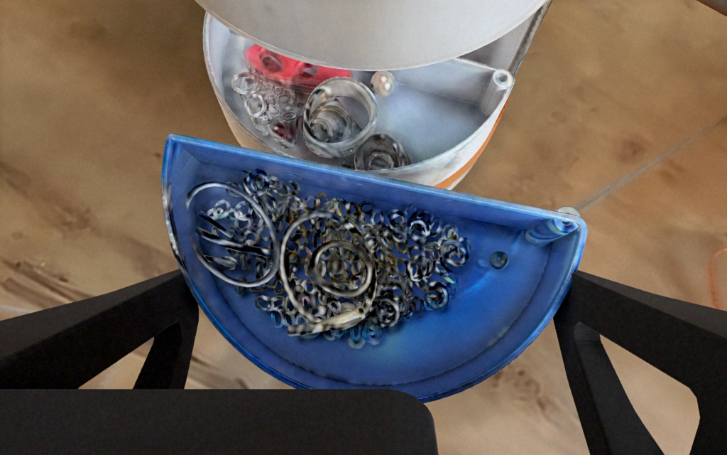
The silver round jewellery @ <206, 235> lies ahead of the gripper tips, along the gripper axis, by 12 millimetres.
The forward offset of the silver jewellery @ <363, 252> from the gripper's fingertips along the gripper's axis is 7 millimetres.
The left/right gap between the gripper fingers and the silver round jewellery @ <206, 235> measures 43 millimetres to the left.
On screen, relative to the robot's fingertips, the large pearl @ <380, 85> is higher.
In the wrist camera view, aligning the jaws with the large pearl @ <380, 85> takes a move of 2 millimetres to the right and 30 millimetres up.
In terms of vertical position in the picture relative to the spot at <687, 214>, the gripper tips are further down.
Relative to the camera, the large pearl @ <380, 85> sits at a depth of 210 millimetres.
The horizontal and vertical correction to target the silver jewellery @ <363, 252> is 3 millimetres to the left and 7 millimetres up.
